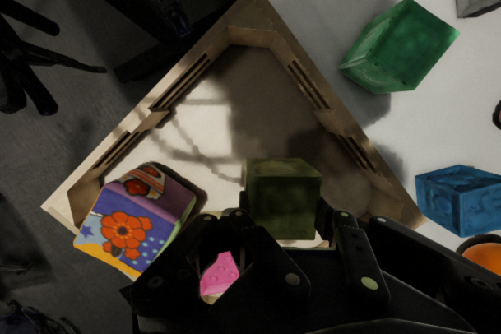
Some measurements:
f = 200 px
Laterally, the blue block at [484, 199] lies away from the gripper tips by 8.3in to the right.
The blue block at [484, 199] lies ahead of the gripper tips, along the gripper axis, by 1.2in.
